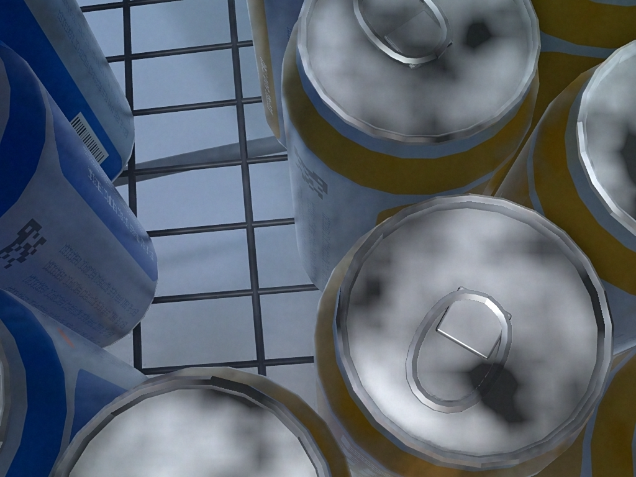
Could you check if the can located at <408, 322> is closer to the camera than 80 millimetres?
Nope.
Find the depth of the grey wire shopping cart located at <195, 161>. Don't use digits.
Six hundred forty-six millimetres.
How far is the surface at <365, 381> from where the picture was taken? Don't use digits.
One hundred forty-eight millimetres.
Please identify which of the surface at <372, 192> and the surface at <475, 324> is nearest the camera.
The surface at <475, 324>.
How far away does the surface at <483, 467> sit from the point where this was shot? Don't use digits.
One hundred forty-five millimetres.
